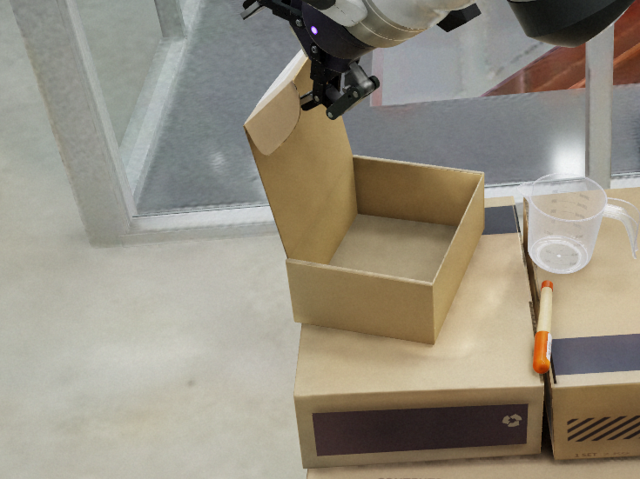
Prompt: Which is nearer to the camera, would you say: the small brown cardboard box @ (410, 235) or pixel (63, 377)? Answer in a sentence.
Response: The small brown cardboard box @ (410, 235) is closest.

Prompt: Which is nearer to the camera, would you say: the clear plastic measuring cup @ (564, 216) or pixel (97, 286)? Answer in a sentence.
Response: The clear plastic measuring cup @ (564, 216) is closest.

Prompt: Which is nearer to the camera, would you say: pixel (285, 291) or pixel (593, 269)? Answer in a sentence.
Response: Pixel (593, 269) is closest.

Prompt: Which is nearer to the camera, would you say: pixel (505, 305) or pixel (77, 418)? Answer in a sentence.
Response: Pixel (505, 305) is closest.

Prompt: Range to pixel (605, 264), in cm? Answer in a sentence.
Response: Its depth is about 120 centimeters.

